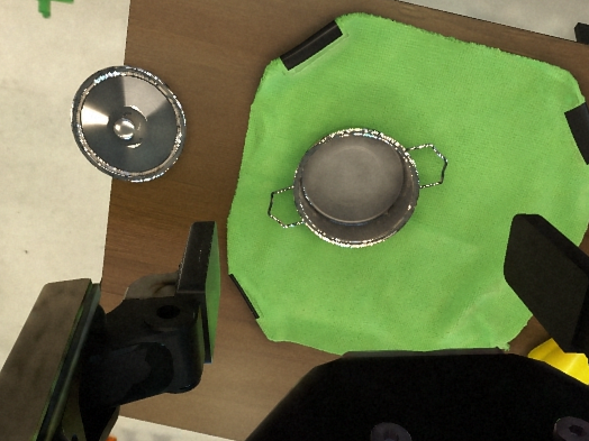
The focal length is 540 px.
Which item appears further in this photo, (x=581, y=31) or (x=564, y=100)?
(x=581, y=31)

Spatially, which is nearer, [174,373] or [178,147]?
[174,373]

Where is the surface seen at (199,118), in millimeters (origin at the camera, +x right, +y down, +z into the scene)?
(-78, -84, 442)

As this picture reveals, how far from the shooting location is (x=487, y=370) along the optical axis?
0.315 ft

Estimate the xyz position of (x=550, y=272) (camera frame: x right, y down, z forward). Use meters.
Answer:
(0.065, 0.013, 0.141)

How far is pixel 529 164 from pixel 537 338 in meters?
0.171

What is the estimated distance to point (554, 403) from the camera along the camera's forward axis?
0.088 meters

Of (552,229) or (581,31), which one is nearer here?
(552,229)

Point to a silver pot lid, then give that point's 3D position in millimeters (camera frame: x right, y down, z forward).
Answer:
[138, 122], at (-128, -81, 441)

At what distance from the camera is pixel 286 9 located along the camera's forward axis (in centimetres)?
40.9

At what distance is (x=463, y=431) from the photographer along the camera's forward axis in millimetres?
83

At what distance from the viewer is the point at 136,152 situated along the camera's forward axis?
0.451 m

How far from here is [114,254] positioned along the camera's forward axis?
491mm

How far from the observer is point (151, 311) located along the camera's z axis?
0.114 m

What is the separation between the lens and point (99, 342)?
0.340 feet

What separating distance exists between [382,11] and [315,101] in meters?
0.083

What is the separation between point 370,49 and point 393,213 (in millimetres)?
133
